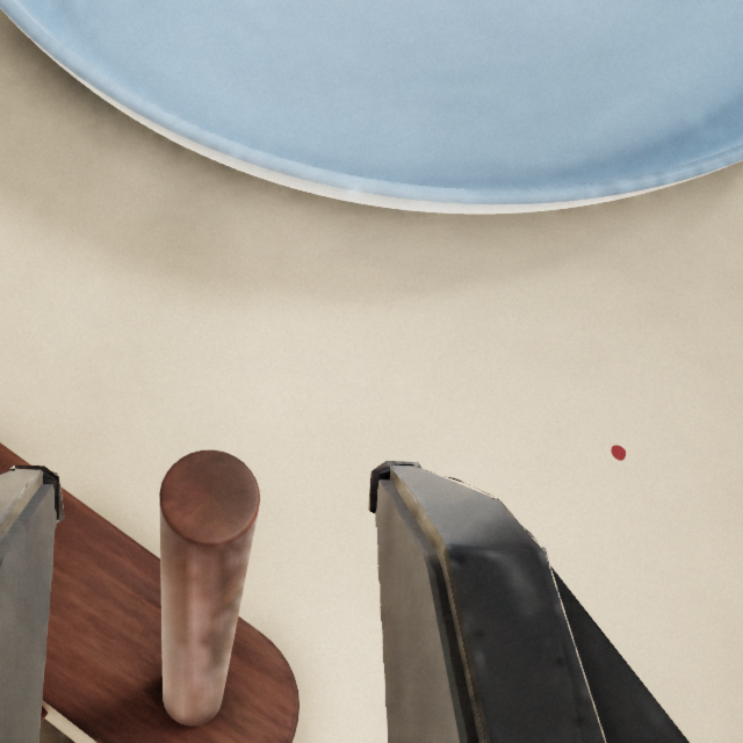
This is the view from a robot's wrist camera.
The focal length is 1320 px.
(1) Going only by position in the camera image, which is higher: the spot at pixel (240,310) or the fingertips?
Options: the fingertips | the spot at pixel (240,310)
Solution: the spot at pixel (240,310)
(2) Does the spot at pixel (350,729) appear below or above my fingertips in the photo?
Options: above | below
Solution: below
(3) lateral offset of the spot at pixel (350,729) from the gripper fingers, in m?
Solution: 0.020 meters right
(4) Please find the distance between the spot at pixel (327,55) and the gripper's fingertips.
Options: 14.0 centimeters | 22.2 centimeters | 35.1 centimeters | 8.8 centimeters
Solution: 14.0 centimeters
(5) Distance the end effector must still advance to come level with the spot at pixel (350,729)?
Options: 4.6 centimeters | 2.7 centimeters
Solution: 4.6 centimeters
